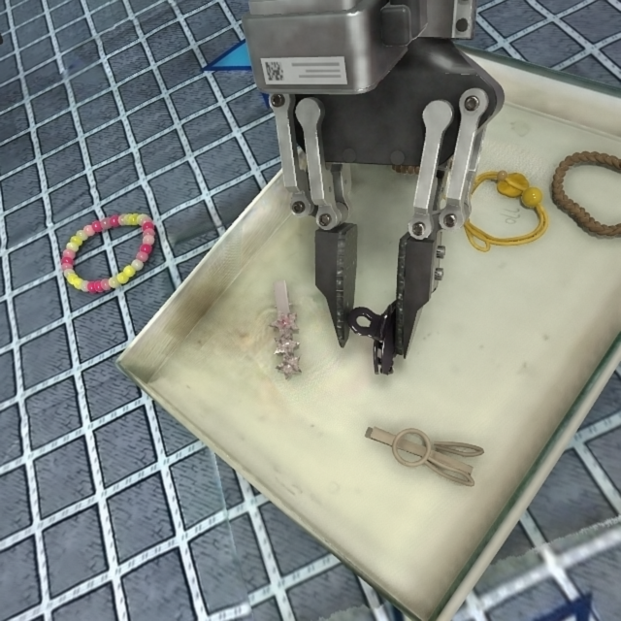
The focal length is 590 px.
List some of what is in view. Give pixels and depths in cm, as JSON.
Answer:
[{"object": "star hair clip", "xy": [284, 344], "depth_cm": 33.0}, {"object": "yellow hair tie", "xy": [516, 186], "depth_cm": 34.3}, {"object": "beige hair clip", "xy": [397, 441], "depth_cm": 28.9}, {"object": "pink yellow bead bracelet", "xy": [145, 248], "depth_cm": 39.2}, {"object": "brown braided hair tie", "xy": [595, 156], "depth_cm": 34.1}]

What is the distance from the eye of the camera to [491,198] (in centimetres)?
35.0

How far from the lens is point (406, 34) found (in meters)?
0.17

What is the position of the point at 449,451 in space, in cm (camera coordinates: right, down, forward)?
(6.6, 6.7, 28.1)

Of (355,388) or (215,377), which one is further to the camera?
(215,377)

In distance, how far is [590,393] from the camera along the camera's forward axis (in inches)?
10.22

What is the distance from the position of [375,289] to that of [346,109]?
124 mm

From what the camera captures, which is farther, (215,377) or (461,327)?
(215,377)

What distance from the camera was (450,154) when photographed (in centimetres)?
22.9

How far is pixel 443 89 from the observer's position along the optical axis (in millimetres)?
222

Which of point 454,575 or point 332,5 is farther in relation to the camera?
point 454,575

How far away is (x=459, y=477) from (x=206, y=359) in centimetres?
15.6

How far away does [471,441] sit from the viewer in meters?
0.29

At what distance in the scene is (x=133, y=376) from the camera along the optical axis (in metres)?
0.32

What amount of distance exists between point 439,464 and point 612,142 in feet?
0.72

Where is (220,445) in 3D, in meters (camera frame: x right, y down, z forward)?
(-0.048, 0.073, 0.320)

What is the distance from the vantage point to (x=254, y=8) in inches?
6.92

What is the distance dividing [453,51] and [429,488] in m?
0.19
